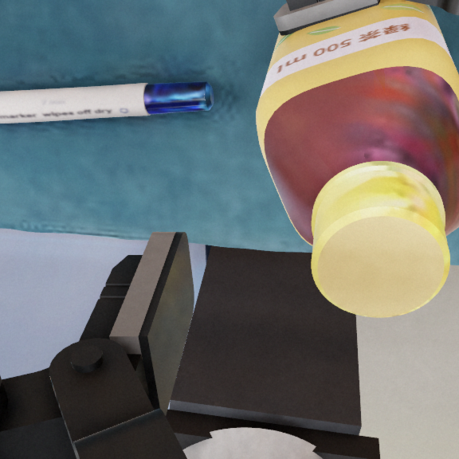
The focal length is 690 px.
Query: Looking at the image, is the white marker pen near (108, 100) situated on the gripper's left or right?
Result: It's left for the white marker pen near (108, 100).
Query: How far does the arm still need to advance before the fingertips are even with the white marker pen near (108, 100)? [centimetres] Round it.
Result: Around 21 cm forward.
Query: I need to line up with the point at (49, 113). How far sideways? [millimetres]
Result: Best guess: 145 mm left.
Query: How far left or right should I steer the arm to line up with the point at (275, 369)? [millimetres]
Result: 41 mm left, roughly.
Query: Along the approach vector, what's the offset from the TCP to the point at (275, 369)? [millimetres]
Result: Looks like 272 mm.
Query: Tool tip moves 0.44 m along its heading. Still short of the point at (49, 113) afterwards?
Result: no
